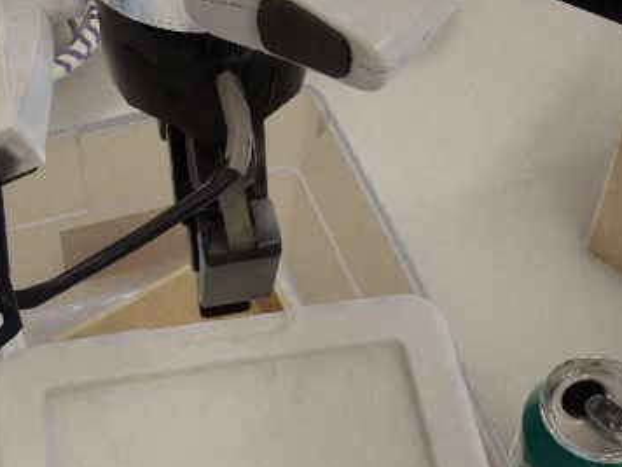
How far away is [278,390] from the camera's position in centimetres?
64.8

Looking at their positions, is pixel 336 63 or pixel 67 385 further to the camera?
pixel 67 385

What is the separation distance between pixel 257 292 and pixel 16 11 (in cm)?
14.9

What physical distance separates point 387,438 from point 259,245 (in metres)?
0.155

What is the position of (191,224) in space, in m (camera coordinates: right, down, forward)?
(-0.045, -0.003, 0.562)

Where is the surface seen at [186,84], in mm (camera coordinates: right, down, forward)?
(-41, -49, 491)

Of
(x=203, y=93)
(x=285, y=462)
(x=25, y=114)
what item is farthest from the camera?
(x=285, y=462)

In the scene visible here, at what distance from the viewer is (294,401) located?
645mm

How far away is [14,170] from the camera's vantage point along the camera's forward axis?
1.461 ft

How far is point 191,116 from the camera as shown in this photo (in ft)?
1.651

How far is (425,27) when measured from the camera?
17.47 inches

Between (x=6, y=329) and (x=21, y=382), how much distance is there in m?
0.242

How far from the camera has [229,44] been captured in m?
0.484

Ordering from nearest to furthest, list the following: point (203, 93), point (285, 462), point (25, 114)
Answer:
point (25, 114)
point (203, 93)
point (285, 462)

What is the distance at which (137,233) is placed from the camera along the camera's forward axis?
43.7 centimetres

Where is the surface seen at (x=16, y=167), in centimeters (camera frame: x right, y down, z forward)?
(-8.7, -2.0, 44.4)

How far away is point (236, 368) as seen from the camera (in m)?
0.653

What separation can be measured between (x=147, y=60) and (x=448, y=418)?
0.231 meters

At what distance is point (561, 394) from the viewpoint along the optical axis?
67.2 centimetres

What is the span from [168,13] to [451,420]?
0.256m

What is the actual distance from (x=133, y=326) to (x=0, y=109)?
0.318 metres

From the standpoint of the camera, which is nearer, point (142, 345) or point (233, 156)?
point (233, 156)

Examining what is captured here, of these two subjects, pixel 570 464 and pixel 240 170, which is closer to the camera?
pixel 240 170
